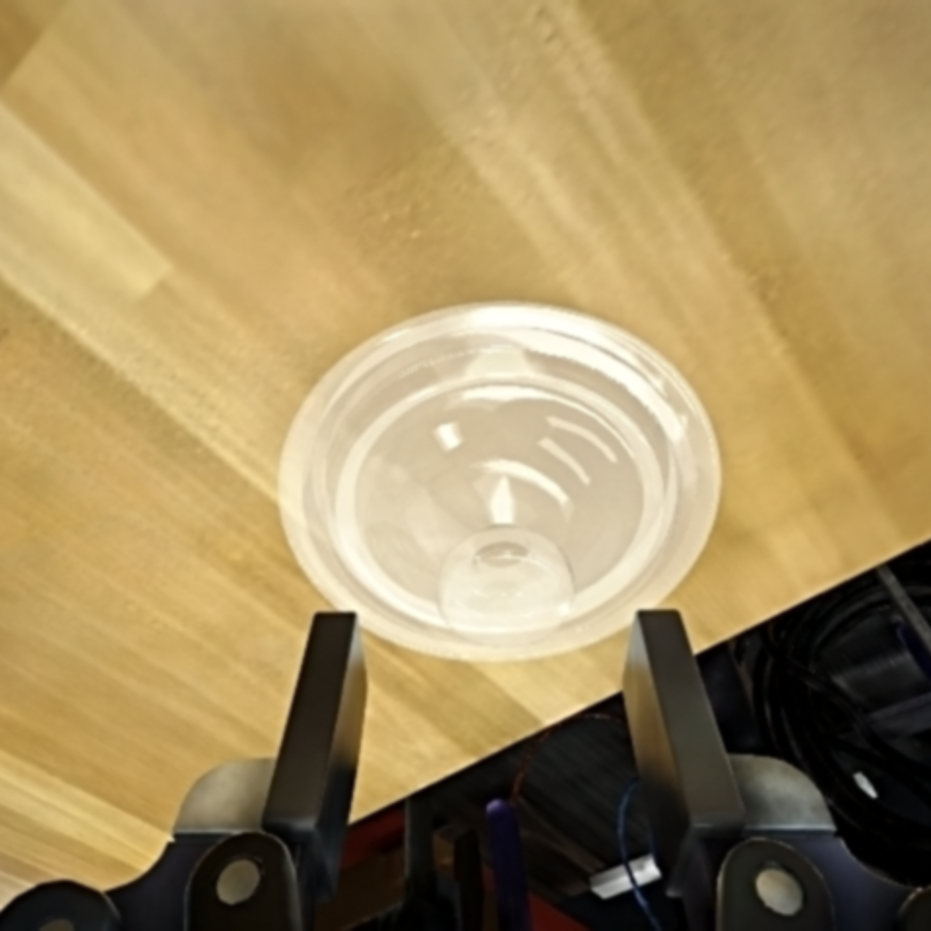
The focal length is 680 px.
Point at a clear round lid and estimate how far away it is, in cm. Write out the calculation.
Position in the image: (561, 462)
Edges: (277, 481), (721, 481)
Apparent size = 721 − 277 = 444 px
Real size ≈ 9.1 cm
Depth = focal length × real size / apparent size = 680 × 9.1 / 444 = 13.9 cm
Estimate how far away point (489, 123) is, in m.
0.113
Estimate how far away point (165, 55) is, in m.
0.108
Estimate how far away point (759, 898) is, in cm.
7.5
